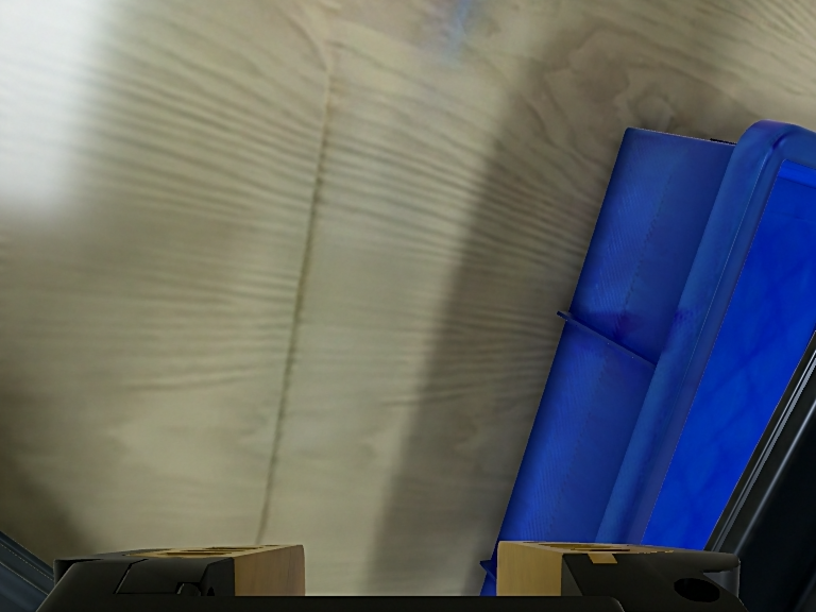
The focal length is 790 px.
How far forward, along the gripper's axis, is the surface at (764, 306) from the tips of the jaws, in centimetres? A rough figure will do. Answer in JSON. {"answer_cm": 32}
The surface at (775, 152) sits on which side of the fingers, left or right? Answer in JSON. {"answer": "right"}
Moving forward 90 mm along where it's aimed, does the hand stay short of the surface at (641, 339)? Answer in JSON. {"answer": true}
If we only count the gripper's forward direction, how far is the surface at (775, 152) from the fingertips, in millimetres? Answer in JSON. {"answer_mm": 145}
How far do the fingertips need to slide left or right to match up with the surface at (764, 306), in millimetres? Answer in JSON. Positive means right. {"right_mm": 221}
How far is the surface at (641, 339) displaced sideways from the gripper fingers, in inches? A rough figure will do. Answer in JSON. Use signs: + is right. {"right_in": 4}
